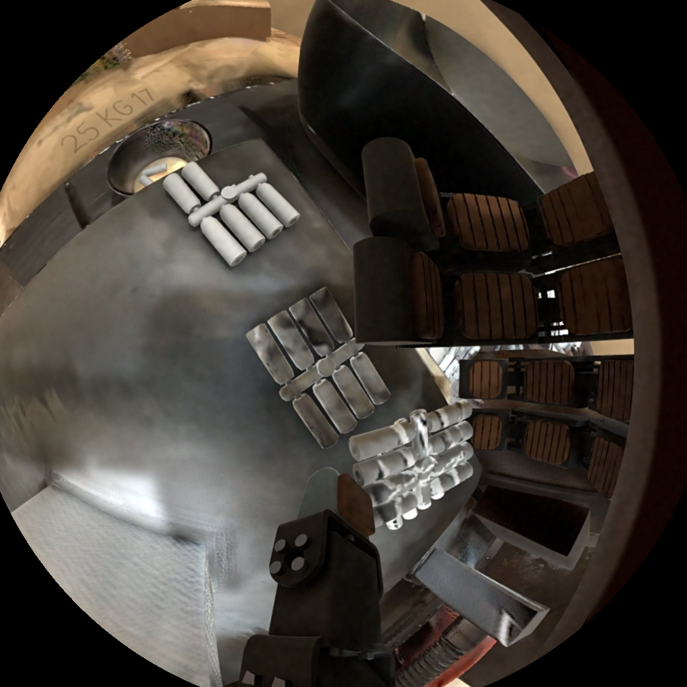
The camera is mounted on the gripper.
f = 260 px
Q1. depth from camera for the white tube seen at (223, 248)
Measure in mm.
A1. 97 mm

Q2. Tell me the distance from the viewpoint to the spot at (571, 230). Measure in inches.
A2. 2 in

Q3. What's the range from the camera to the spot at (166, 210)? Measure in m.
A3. 0.09 m

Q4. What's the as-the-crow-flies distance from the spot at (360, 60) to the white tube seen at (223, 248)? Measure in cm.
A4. 18 cm

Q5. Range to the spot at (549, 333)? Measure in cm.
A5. 6 cm

